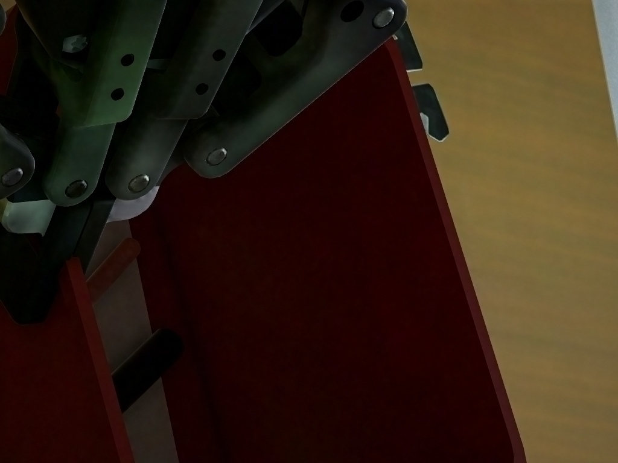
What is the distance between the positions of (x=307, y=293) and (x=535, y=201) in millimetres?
202

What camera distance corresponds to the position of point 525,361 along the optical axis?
801mm

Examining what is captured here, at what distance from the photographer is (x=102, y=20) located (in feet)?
1.587

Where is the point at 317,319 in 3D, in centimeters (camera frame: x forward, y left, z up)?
(65.0, -0.2, -2.4)

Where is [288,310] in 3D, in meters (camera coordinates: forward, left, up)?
(0.656, 0.005, -0.021)

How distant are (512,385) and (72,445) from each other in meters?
0.279

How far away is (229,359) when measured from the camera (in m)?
0.669

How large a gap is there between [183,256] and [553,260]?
191mm

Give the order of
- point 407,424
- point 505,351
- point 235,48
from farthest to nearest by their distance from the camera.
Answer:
point 505,351, point 407,424, point 235,48

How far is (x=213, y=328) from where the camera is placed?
26.49 inches

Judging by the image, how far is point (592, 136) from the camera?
869 millimetres

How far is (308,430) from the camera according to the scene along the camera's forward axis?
652mm

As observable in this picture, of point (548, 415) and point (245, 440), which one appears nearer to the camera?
point (245, 440)

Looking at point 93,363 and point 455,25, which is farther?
point 455,25

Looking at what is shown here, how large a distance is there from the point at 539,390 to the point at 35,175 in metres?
0.323

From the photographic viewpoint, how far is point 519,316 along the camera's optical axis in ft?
2.651

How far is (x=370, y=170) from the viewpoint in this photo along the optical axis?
638 mm
